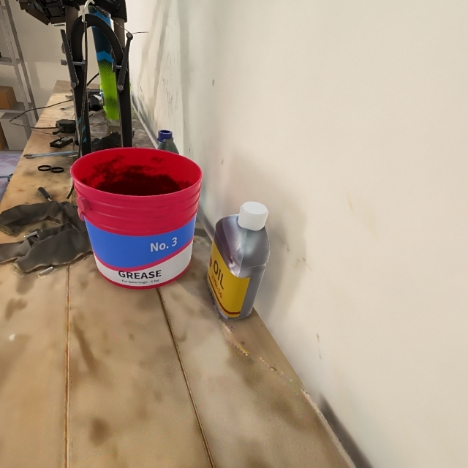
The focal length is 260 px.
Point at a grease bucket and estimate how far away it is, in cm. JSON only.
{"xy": [127, 186], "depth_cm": 53.2}
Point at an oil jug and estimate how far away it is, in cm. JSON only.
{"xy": [228, 276], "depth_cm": 39.6}
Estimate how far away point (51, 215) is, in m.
0.59
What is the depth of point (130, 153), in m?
0.50
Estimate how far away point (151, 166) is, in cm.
52.7
